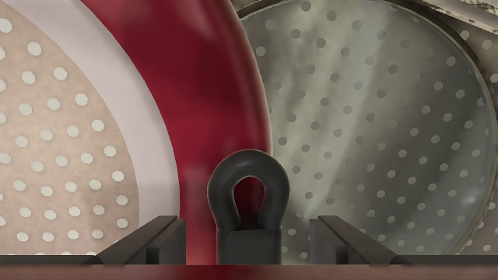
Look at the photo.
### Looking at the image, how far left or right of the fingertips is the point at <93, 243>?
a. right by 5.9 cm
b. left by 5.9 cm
b

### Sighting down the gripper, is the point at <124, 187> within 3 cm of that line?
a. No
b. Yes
a

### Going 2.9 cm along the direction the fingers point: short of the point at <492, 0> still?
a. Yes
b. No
b

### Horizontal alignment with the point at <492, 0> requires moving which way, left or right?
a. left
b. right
b

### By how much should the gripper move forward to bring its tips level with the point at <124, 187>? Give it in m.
0.009 m.

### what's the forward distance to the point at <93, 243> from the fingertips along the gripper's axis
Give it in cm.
1.6 cm.

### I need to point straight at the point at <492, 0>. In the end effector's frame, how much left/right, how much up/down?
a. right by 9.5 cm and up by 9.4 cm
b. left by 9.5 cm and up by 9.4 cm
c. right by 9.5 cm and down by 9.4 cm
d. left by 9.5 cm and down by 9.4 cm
a

